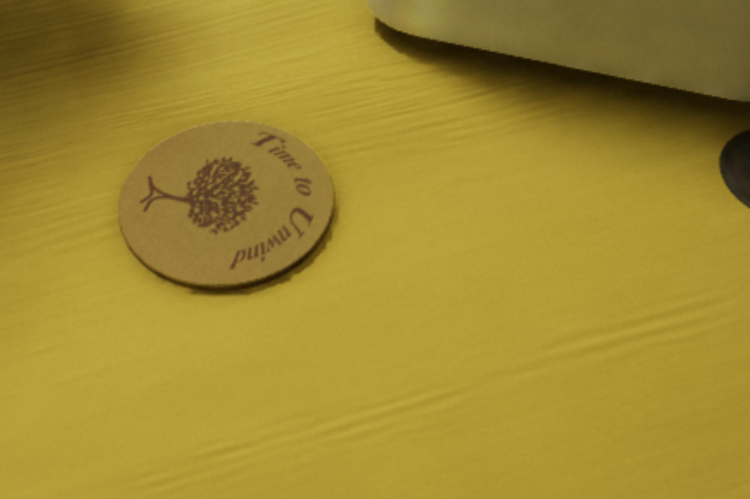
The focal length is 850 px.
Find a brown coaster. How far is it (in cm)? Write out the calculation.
Position in the image: (207, 191)
Opposite edges: (119, 205), (335, 205)
Size in the image = 335 - 119 = 216 px
True size ≈ 9.7 cm
Distance = focal length × true size / size in the image = 850 × 9.7 / 216 = 38.2 cm
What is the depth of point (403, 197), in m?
0.384
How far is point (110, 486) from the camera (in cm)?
30.9
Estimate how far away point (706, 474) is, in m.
0.305
